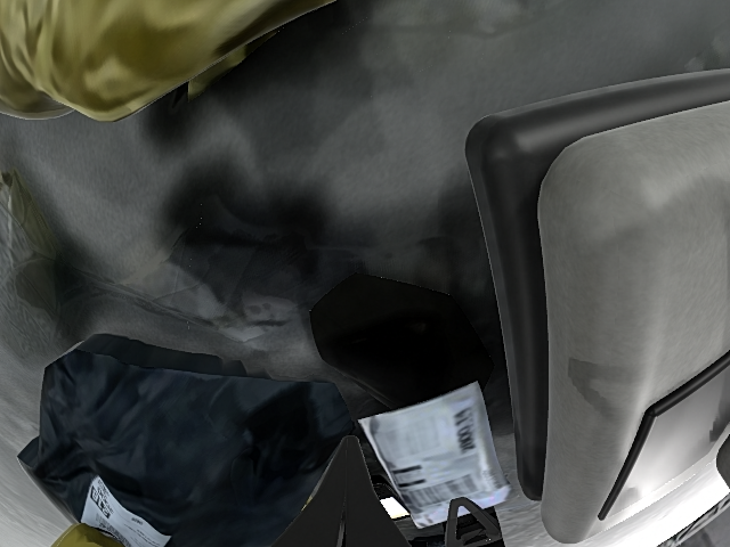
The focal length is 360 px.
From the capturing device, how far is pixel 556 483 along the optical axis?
244 mm

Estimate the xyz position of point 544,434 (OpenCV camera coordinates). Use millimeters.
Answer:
(171, 154, 288)

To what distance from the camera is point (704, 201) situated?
3.70 inches

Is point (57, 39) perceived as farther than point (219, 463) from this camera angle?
No

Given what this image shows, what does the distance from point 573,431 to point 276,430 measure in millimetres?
279

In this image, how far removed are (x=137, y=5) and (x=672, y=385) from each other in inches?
11.96

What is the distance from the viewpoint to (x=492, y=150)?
176mm

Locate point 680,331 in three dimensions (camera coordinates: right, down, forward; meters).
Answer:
(0.147, 0.027, 0.119)

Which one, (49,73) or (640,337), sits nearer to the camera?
(49,73)

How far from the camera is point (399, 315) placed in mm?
302

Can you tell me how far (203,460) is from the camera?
312 millimetres

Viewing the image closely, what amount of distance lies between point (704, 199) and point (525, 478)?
39.2 centimetres

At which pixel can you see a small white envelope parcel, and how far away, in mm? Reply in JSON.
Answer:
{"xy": [414, 450], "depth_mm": 319}

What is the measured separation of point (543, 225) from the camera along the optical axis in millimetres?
152

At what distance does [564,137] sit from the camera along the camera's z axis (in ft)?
0.53

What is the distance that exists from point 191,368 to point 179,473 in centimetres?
12.2

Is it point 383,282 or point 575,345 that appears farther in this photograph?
point 383,282

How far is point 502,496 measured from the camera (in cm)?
33.1
